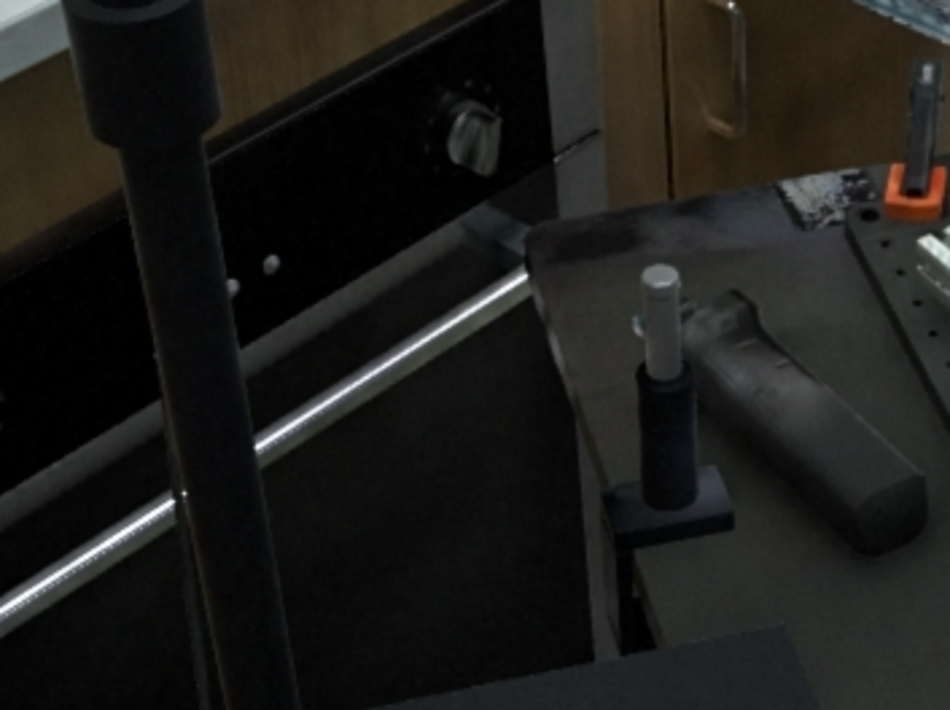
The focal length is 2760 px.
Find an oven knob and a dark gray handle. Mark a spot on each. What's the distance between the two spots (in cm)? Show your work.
Oven knob: at (469, 127), depth ≈ 163.3 cm
Dark gray handle: at (827, 428), depth ≈ 123.4 cm
Offset across the image ≈ 27.8 cm
Depth offset = 163.3 - 123.4 = 39.9 cm
Straight-line distance = √(offset across the image² + depth offset²) = √(27.8² + 39.9²) = 48.6 cm
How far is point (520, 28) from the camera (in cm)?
165.6
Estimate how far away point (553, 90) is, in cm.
170.2
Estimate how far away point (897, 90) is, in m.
2.06
